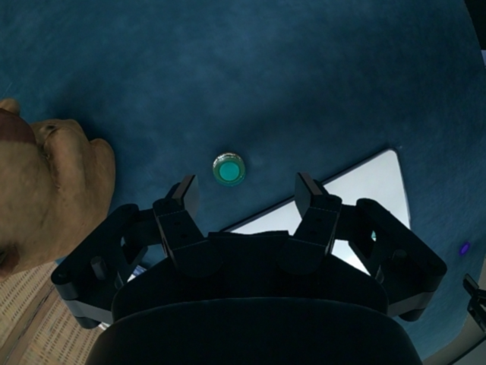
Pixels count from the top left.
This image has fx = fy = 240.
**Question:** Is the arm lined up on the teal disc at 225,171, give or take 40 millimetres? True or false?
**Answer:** true

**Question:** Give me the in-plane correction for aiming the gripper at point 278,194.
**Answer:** right: 34 millimetres and down: 43 millimetres

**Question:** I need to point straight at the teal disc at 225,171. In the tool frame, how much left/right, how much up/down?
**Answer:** left: 19 millimetres and down: 13 millimetres

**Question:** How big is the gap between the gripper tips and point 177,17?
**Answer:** approximately 167 millimetres

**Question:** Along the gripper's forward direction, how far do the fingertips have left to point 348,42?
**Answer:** approximately 83 millimetres

